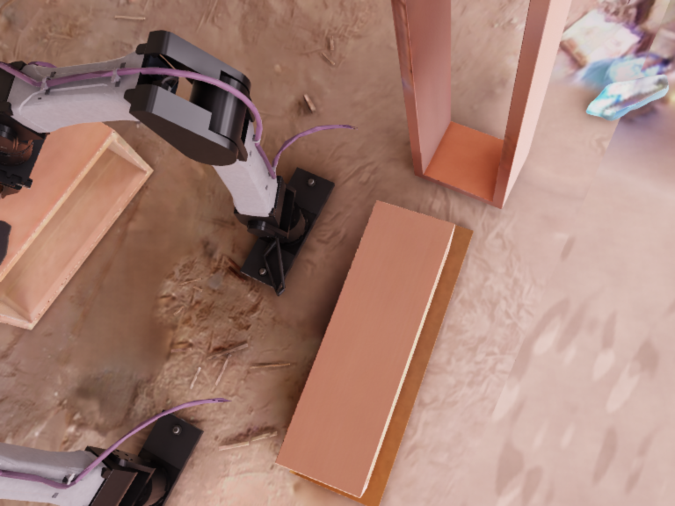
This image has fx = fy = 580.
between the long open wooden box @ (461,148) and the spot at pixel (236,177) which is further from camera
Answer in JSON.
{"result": "long open wooden box @ (461,148)"}
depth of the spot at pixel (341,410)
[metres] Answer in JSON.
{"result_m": 0.752}
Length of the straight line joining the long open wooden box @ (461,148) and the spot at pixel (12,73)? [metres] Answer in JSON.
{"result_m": 0.655}
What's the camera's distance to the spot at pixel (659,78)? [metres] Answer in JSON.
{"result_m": 0.958}
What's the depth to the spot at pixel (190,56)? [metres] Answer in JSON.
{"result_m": 0.586}
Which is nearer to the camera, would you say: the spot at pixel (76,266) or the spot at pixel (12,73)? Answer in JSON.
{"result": "spot at pixel (12,73)"}
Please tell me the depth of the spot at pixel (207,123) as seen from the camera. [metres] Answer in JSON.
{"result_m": 0.591}
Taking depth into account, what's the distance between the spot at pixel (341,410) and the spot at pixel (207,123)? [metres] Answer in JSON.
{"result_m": 0.397}
